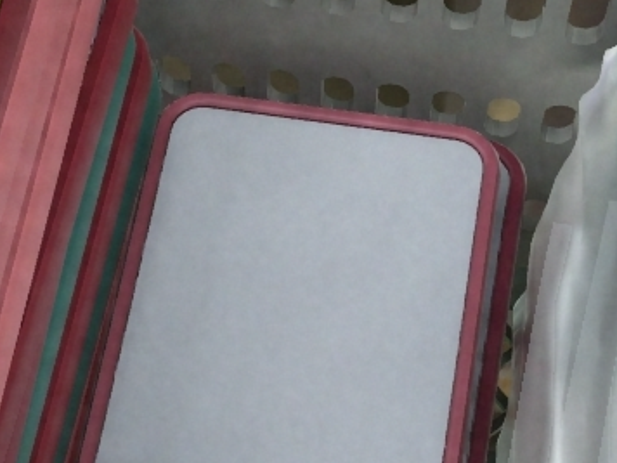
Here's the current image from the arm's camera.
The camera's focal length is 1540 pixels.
Operator: What's the z-distance of the point at (508,186) from the camera, in cm? No need to be exact.
Robot: 35 cm
Operator: i need the depth for the point at (449,146)
Use cm. No need to be exact.
Robot: 34 cm
Operator: From this vantage point, how far off is the point at (115,351), in cm? No need to be exact.
Robot: 32 cm
Operator: What distance is the point at (612,9) from the camera at, in cm? No need to be exact.
Robot: 32 cm
Operator: distance camera the point at (359,439)
Use cm. No need to be exact.
Robot: 31 cm
Operator: camera to the point at (470,302) distance pls
Use cm. No need to be exact.
Robot: 32 cm
Operator: Please tell me the depth of the point at (460,375) as seen from the camera. Use cm. No need to be exact.
Robot: 32 cm
Operator: how far apart the point at (449,146) and the point at (359,439)
Use cm. No need to be exact.
Robot: 7 cm
